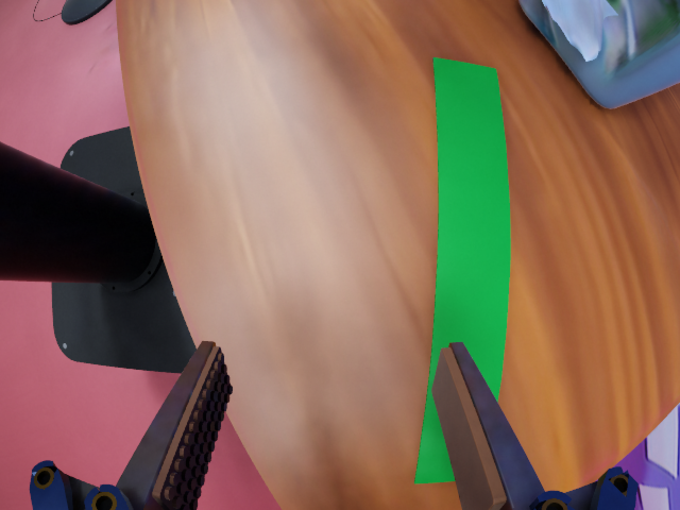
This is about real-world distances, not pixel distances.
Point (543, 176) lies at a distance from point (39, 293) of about 146.7cm.
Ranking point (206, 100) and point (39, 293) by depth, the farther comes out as point (39, 293).
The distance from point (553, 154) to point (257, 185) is 20.9cm.
